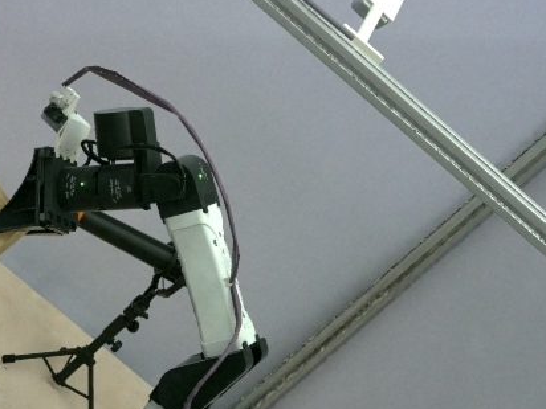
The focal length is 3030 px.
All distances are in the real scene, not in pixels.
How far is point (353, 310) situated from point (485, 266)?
268 millimetres

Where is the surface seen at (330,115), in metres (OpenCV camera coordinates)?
(0.083, -0.128, 4.386)

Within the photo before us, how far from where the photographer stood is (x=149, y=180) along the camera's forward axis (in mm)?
3646

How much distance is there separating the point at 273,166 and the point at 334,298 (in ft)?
0.78

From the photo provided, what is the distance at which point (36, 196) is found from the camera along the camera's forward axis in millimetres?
3708

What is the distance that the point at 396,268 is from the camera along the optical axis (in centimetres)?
445.5

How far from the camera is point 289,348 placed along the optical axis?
456.5cm

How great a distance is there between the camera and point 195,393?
3.62 meters

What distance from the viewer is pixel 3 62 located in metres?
4.36

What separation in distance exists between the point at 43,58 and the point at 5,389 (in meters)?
0.49

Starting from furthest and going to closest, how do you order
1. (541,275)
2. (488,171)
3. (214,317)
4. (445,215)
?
(445,215) → (541,275) → (214,317) → (488,171)

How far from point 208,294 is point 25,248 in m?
0.89

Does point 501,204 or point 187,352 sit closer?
point 501,204

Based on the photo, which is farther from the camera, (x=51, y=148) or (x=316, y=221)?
(x=316, y=221)

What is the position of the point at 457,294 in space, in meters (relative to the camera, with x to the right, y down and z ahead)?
(0.263, 0.128, 4.313)

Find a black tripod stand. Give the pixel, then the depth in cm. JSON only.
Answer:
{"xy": [139, 305], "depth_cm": 423.9}

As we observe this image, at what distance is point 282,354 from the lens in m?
4.57

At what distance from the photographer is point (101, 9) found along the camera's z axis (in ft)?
14.17

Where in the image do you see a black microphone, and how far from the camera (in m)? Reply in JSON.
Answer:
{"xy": [143, 250], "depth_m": 4.176}
